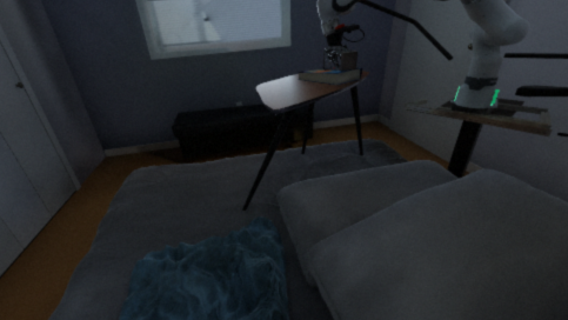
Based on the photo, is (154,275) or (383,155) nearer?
(154,275)

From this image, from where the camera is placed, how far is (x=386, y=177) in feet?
3.102

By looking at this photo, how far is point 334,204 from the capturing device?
82.4 centimetres

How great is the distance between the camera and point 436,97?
2.333 meters

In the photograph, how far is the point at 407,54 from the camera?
257.8 cm

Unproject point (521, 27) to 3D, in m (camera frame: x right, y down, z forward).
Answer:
(0.930, -0.527, 1.075)

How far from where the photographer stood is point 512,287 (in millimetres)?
538

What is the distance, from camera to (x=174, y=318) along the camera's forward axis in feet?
1.983

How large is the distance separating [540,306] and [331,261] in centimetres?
38.8

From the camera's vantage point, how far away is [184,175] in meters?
1.299

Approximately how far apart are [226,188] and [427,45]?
2265 millimetres

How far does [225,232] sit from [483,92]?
135.8cm

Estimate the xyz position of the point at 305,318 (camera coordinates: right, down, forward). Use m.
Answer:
(0.048, 0.423, 0.672)

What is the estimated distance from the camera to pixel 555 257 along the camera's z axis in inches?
22.67

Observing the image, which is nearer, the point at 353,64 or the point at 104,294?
the point at 104,294

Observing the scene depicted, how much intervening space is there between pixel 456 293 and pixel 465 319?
0.136 feet

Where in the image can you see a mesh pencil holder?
[346,60]

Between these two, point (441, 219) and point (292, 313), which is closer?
point (441, 219)
